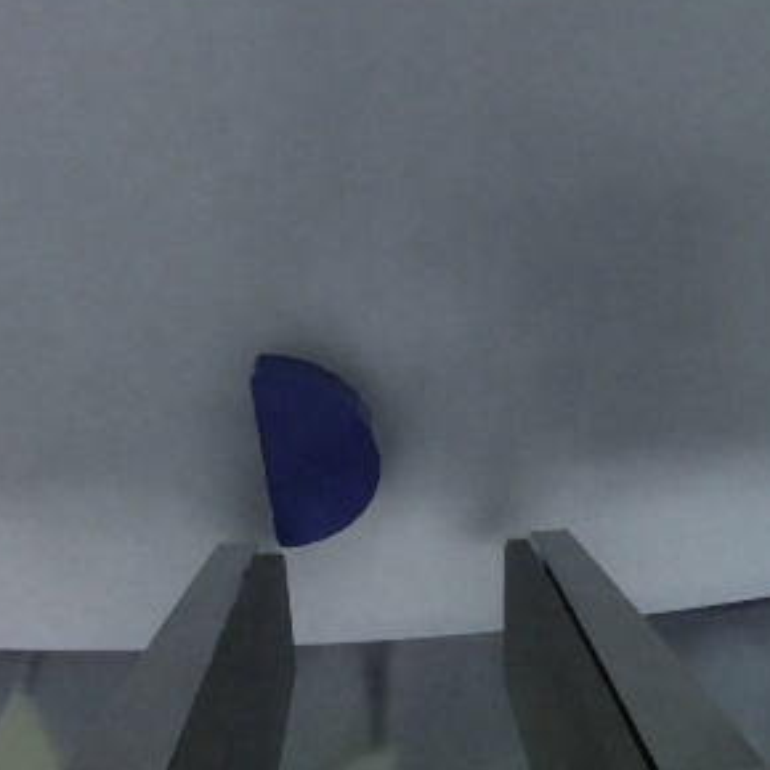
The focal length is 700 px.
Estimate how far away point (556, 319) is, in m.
0.072
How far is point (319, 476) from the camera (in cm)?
7.9
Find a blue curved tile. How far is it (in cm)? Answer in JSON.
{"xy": [317, 492], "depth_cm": 8.1}
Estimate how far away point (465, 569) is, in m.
0.097
